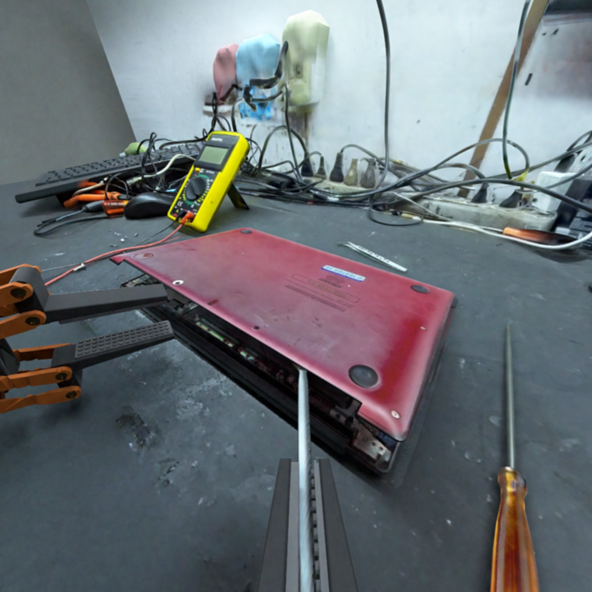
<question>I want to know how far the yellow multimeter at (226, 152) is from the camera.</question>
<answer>Around 452 millimeters</answer>
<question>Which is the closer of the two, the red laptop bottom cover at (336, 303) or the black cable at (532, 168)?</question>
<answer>The red laptop bottom cover</answer>
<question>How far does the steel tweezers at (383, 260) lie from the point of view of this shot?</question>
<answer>Around 363 millimeters</answer>
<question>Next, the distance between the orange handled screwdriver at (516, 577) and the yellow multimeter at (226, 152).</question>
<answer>Around 563 millimeters</answer>
